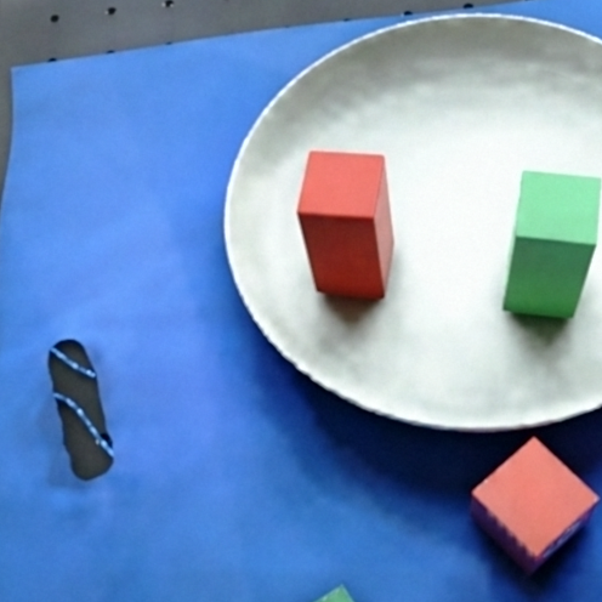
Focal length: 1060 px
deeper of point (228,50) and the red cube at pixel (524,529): point (228,50)
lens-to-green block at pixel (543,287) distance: 399 mm
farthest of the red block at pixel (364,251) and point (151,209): point (151,209)
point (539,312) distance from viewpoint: 418 mm
